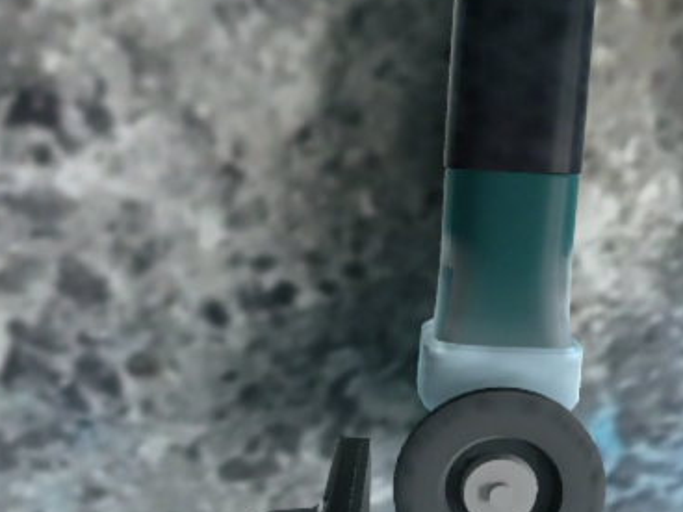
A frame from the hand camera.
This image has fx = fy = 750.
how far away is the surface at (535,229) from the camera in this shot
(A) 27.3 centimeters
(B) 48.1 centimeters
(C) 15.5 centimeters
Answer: A
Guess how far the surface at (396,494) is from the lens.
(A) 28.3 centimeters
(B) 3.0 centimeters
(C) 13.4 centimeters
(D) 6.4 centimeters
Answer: A
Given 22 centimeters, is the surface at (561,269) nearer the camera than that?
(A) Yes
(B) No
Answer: B
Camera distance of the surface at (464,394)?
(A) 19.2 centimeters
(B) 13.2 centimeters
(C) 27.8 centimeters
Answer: C
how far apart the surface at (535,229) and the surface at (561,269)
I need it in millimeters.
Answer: 20 millimeters
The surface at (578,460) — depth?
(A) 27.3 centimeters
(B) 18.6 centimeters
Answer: A
